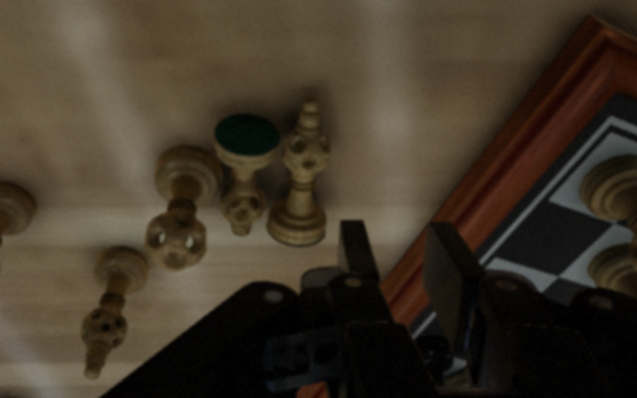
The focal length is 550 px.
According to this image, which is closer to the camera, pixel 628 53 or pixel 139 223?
pixel 628 53

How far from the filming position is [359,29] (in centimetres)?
21.8

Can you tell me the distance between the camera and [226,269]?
299 mm

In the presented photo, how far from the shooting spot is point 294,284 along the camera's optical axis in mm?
311

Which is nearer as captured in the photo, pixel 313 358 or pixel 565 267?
pixel 313 358

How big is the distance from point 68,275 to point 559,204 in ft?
0.831

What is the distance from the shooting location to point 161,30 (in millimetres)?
212

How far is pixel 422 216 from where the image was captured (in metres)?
0.284

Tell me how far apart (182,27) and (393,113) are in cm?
9.7

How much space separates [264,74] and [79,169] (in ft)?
0.329

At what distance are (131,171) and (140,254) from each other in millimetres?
54

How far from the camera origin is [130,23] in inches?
8.22

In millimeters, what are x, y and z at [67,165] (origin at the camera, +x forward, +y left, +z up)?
(249, 117, 16)

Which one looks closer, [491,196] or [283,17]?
[283,17]

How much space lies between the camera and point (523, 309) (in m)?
0.116

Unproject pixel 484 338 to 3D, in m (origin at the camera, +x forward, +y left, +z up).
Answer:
(0.127, -0.037, -0.031)

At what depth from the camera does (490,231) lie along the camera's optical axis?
26.6 cm

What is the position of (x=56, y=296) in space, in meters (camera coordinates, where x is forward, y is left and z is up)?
(0.304, 0.149, -0.055)

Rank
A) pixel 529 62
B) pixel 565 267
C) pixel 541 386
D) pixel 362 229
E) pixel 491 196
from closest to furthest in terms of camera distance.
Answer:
pixel 541 386, pixel 362 229, pixel 529 62, pixel 491 196, pixel 565 267

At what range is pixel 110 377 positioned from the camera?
0.357 m

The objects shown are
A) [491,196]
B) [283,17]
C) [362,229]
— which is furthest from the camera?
[491,196]

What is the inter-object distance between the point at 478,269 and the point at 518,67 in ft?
0.416

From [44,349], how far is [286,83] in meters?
0.236
